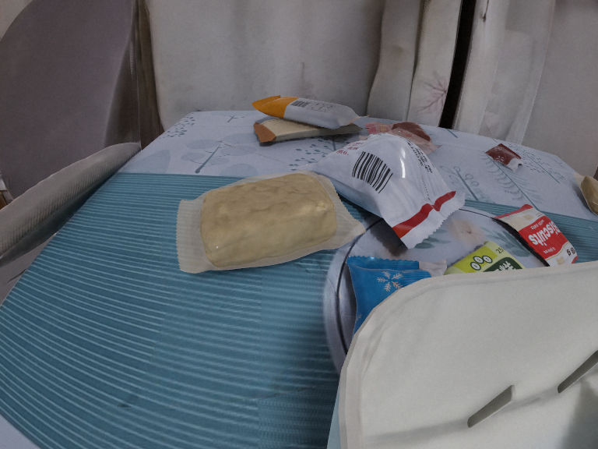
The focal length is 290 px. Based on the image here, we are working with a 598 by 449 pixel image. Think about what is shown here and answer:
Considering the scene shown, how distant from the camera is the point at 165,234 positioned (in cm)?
18.1

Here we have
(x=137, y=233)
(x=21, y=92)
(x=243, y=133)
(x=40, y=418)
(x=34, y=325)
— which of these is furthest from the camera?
(x=21, y=92)

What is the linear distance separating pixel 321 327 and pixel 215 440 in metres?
0.071

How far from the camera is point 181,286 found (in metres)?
0.147

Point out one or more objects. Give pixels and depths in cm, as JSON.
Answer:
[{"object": "yellow pastry packet", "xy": [306, 227], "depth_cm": 15.0}, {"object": "red cookie packet", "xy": [529, 217], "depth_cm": 19.6}, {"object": "white snack bag", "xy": [417, 203], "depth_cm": 17.0}, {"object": "reddish-brown snowflake packet", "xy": [501, 152], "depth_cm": 32.5}]

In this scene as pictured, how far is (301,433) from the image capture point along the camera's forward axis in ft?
0.296

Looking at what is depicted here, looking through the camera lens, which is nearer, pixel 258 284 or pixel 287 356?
pixel 287 356

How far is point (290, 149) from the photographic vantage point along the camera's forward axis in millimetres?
295

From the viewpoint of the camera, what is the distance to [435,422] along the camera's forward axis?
82 millimetres

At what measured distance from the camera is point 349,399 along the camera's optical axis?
0.083 feet

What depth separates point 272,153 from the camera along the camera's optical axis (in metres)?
0.285

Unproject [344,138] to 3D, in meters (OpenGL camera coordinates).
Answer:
(0.054, 0.102, -0.329)

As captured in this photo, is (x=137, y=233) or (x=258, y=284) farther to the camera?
(x=137, y=233)

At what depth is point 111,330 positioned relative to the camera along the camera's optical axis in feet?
0.391

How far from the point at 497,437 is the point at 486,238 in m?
0.147

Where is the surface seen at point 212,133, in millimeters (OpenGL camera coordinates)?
(-107, 112, -333)

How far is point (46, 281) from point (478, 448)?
0.254 metres

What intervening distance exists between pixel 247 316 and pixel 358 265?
0.204ft
